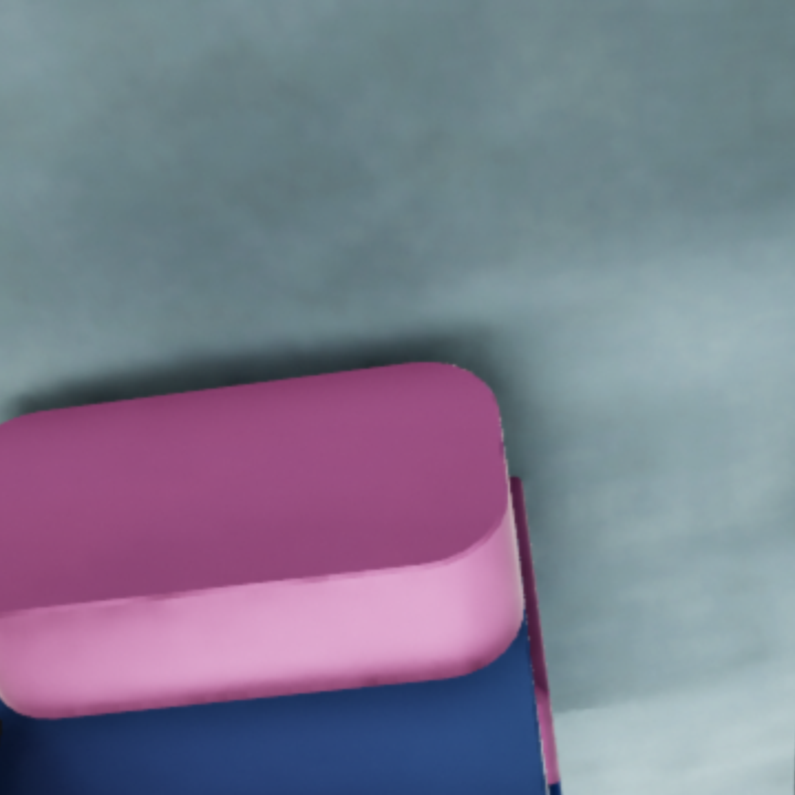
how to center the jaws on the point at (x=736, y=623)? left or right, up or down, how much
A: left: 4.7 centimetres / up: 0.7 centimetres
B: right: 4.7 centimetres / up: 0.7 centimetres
B
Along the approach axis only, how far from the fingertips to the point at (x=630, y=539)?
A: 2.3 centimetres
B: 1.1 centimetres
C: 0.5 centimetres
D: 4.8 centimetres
A
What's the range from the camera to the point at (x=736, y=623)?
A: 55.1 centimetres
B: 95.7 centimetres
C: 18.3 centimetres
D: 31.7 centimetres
C
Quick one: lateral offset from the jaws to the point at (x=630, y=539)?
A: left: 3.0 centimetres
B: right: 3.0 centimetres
B
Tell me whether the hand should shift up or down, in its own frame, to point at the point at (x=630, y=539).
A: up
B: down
A
